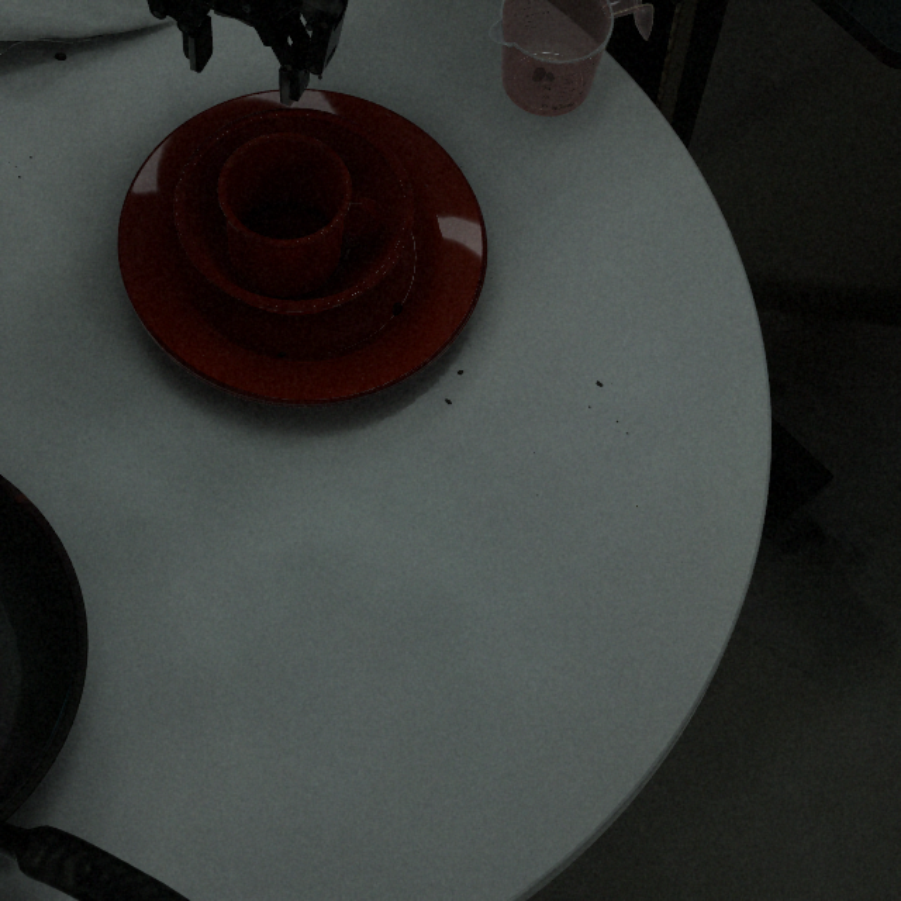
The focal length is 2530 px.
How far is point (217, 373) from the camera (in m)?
1.734
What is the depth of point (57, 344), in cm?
177.4
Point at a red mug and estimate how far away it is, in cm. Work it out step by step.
Location: (297, 221)
Edge pixels: (239, 147), (333, 271)
Size in the image = √((333 − 239)² + (271 − 147)²) = 156 px
Real size ≈ 11.1 cm
Depth = focal length × real size / size in the image = 2530 × 11.1 / 156 = 180.0 cm
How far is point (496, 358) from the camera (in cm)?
179.2
